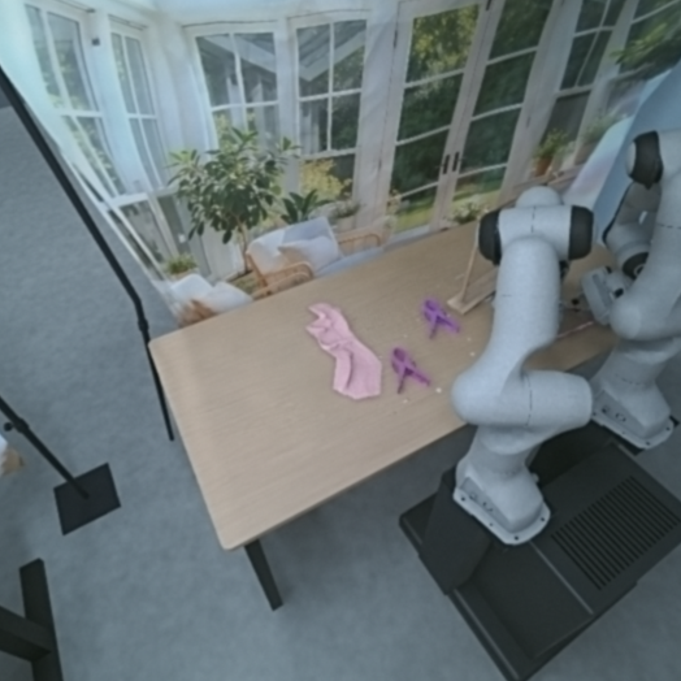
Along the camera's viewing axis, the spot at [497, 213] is 0.95 m out.
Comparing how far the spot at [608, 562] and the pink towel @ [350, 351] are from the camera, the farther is the pink towel @ [350, 351].
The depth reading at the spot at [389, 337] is 1.48 m.
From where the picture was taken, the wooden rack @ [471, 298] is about 1.58 m away.
